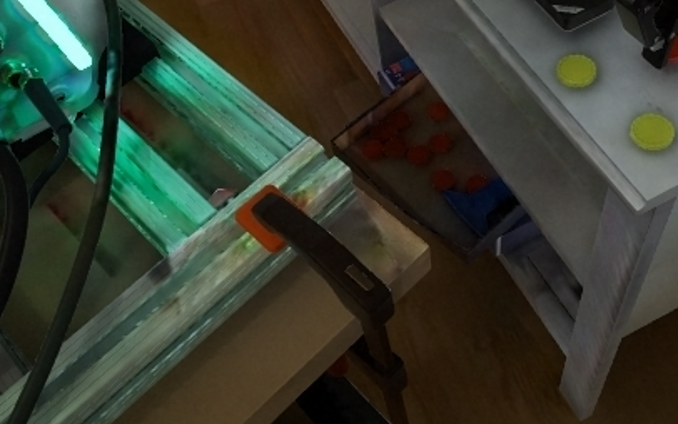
Operator: Estimate the distance from the camera to the yellow token at (x=655, y=129). Use inches. Answer in a sentence.
Robot: The camera is separated from the yellow token at (x=655, y=129) by 23.6 inches.
Operator: How far from the yellow token at (x=655, y=129) is point (x=545, y=227)? Use inches. Answer in a sentence.
Robot: The vector from point (x=545, y=227) to the yellow token at (x=655, y=129) has a length of 13.2 inches.
Operator: Please report the distance between the lens and point (x=109, y=378). Use inches. Answer in a sentence.
Robot: Along the camera's viewing axis, point (x=109, y=378) is 16.3 inches out.
Operator: What's the camera depth reading for point (x=428, y=237)? Use inches. Answer in a sentence.
Robot: The distance from the camera to point (x=428, y=237) is 50.9 inches.
Operator: Which is farther from the spot the photo was taken from, point (x=545, y=227) or point (x=224, y=20)? Answer in a sentence.
Robot: Between point (x=545, y=227) and point (x=224, y=20), the object deeper in the scene is point (x=224, y=20).
